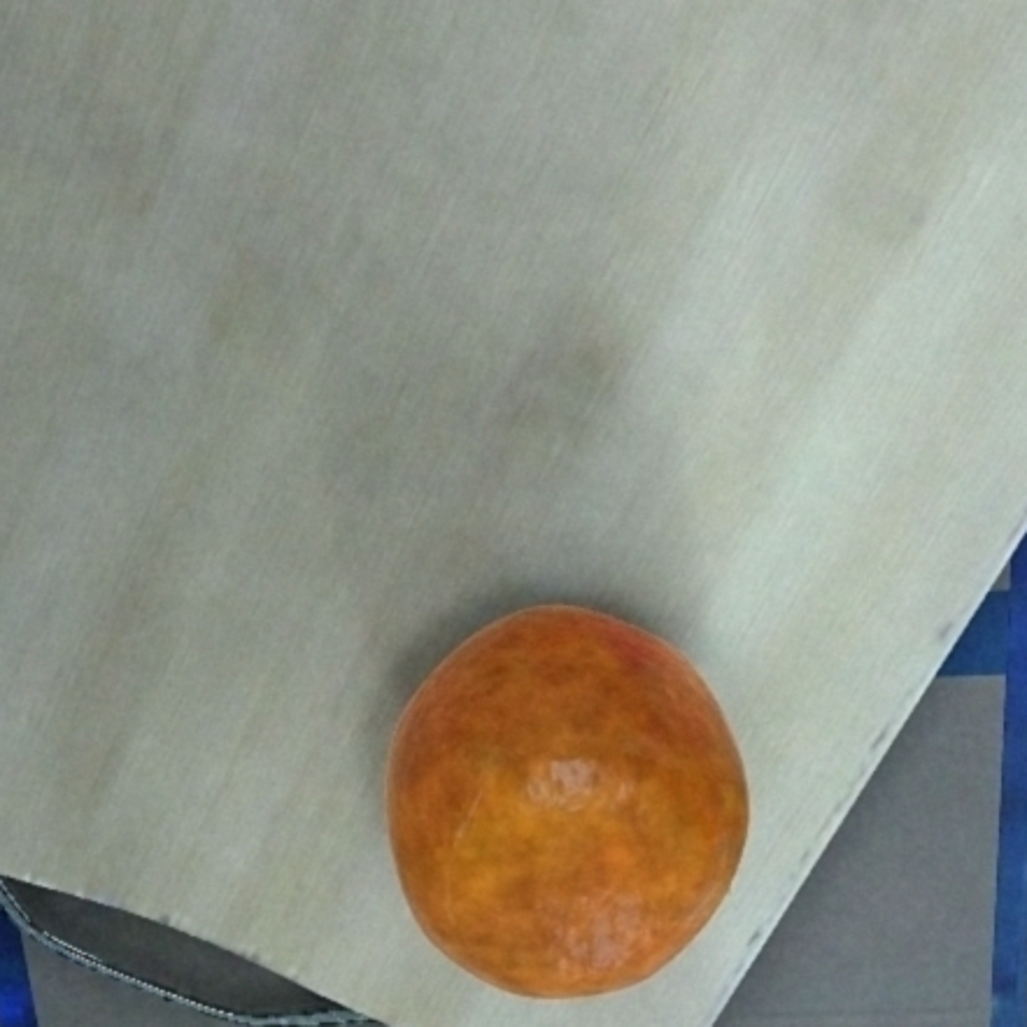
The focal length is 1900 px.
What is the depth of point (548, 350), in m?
0.370
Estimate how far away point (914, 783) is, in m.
0.434
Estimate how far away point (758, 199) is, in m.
0.358
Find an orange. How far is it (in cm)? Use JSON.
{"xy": [562, 762], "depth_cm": 33.8}
